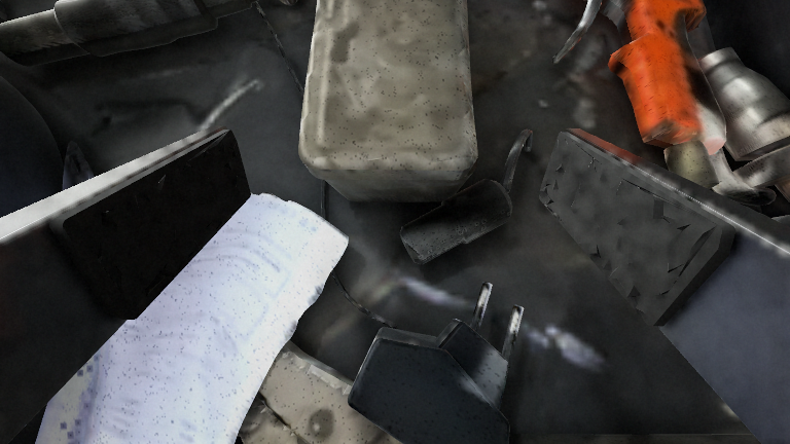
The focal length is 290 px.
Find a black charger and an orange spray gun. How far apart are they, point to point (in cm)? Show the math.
Black charger: at (468, 392), depth ≈ 10.9 cm
Orange spray gun: at (659, 52), depth ≈ 16.1 cm
Gap in the image plane ≈ 19.8 cm
Depth gap = 16.1 − 10.9 = 5.2 cm
Straight-line distance = √(gap in the image plane² + depth gap²) = √(19.8² + 5.2²) = 20.5 cm
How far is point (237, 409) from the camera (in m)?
0.13
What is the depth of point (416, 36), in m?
0.12
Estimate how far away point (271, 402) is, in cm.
12.8
